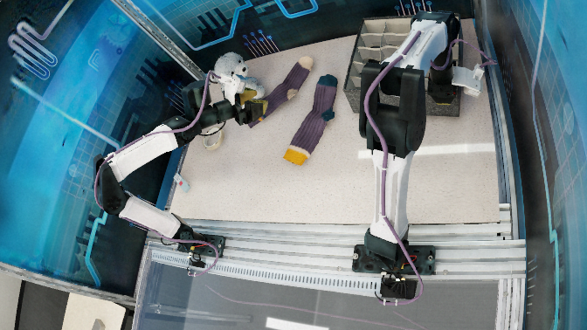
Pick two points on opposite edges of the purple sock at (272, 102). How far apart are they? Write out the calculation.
Physical size ~ 33.1 cm
Edge pixels: (249, 127), (313, 60)
Apparent size = sqrt((313 - 249)**2 + (127 - 60)**2) = 93 px
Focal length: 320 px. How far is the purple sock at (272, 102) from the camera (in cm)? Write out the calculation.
Distance = focal length * physical size / apparent size = 320 * 33.1 / 93 = 113.9 cm
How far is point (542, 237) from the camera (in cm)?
47.9
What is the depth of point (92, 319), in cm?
108.4
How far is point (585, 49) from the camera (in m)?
0.239
